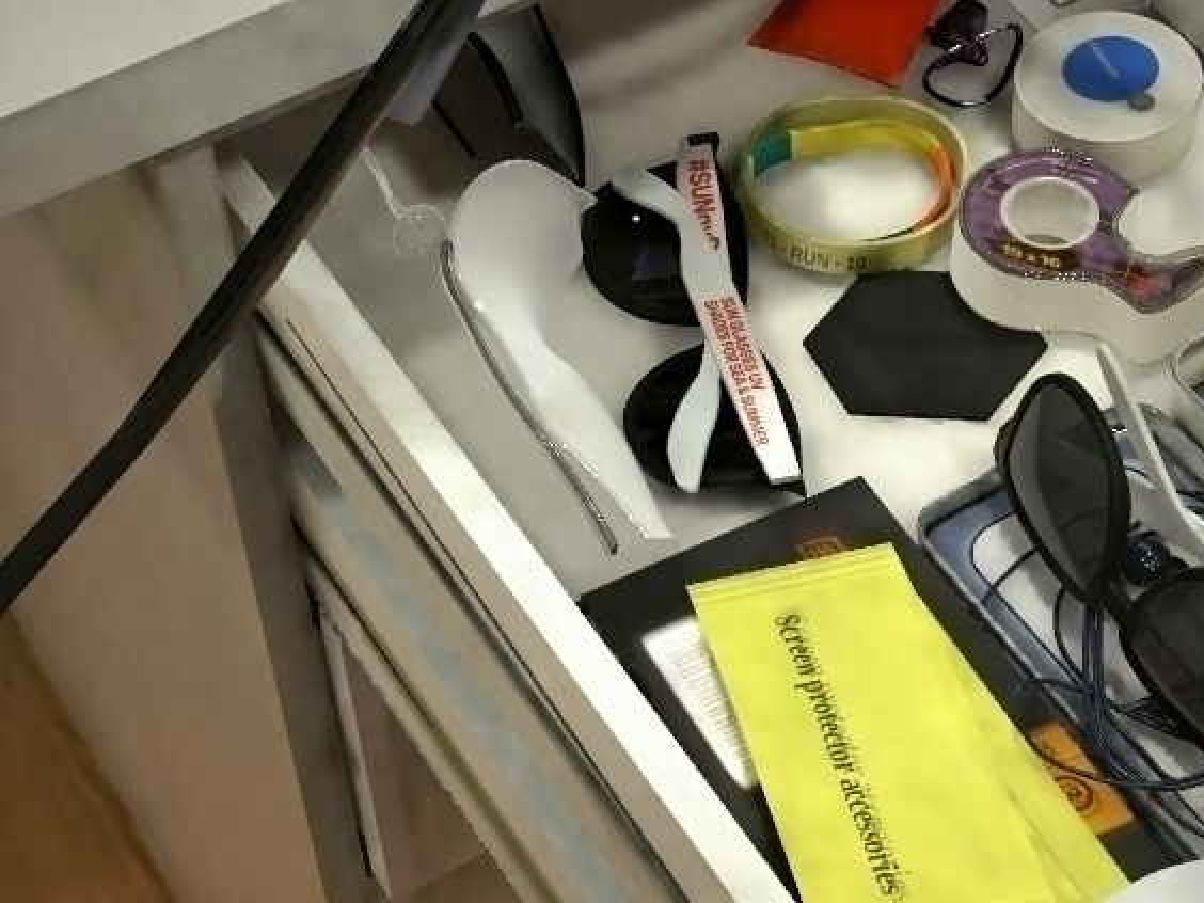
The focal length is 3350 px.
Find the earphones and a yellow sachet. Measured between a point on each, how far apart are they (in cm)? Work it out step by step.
Earphones: at (1089, 688), depth ≈ 87.5 cm
Yellow sachet: at (846, 675), depth ≈ 87.6 cm
Difference across the image ≈ 6.4 cm
Depth difference = 87.6 − 87.5 = 0.1 cm
Distance = √(difference across the image² + depth difference²) = √(6.4² + 0.1²) = 6.4 cm
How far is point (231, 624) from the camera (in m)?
1.11
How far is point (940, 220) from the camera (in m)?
0.99
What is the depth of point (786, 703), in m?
0.87
